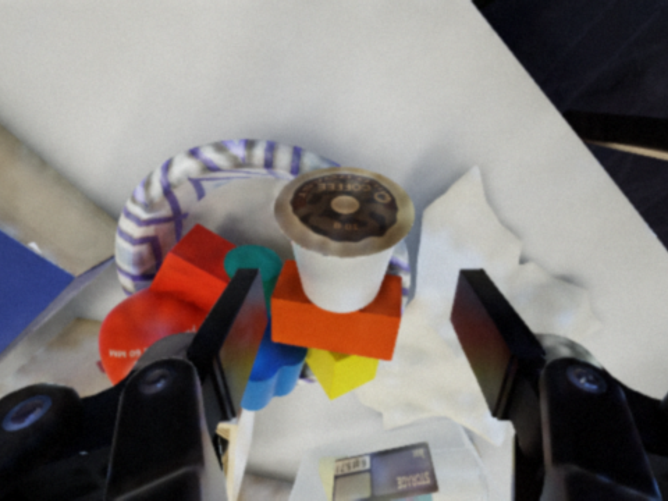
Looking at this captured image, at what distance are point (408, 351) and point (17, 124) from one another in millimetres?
256

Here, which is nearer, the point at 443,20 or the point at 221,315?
the point at 221,315

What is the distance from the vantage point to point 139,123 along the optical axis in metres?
0.16

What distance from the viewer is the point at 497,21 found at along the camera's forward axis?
732 millimetres

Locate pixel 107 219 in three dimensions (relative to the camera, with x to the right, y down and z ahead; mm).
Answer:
(-130, -18, 180)

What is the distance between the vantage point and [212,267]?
0.15 meters

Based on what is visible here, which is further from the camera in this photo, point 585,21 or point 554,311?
point 585,21

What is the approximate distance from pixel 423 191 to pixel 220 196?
0.11m

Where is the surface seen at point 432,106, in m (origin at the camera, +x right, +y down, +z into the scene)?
(0.050, -0.073, 0.152)

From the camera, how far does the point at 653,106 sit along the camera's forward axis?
0.81 m

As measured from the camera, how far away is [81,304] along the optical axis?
0.21m

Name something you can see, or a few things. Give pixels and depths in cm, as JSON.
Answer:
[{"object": "red cube", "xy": [198, 263], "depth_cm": 14.2}, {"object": "yellow block", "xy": [351, 370], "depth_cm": 15.2}, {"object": "orange-red block", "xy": [297, 312], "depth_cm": 13.8}]

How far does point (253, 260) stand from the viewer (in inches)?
6.23

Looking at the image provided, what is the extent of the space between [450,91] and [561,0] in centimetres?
90.9

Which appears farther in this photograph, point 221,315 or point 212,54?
point 212,54

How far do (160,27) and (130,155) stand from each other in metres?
0.07

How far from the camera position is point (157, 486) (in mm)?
37

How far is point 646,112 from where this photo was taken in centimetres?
81.6
